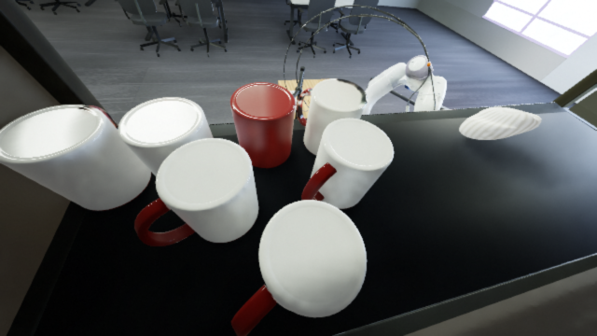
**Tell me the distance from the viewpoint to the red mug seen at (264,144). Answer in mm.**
249 mm

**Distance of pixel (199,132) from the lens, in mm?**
204 mm

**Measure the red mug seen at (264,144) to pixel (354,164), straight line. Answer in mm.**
118 mm

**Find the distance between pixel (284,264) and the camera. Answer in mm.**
135 mm

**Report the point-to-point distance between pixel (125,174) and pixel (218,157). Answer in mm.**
131 mm

